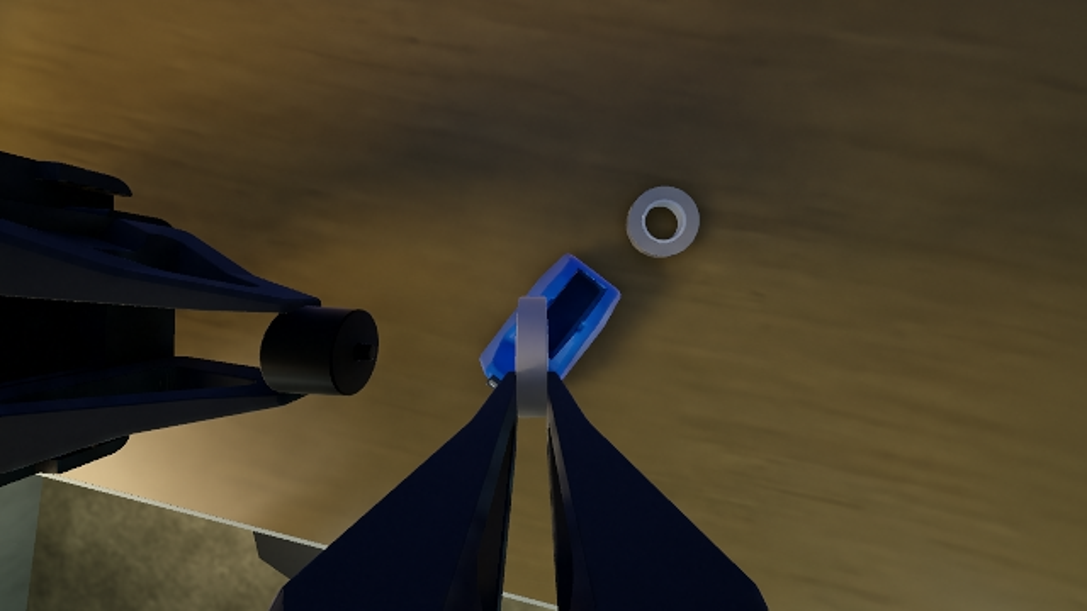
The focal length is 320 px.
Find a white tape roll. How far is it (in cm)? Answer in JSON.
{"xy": [527, 352], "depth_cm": 10.2}
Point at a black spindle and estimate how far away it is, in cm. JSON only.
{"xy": [321, 333], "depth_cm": 8.2}
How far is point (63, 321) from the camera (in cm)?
11.1
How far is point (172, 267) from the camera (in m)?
0.109
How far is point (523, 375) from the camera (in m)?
0.102
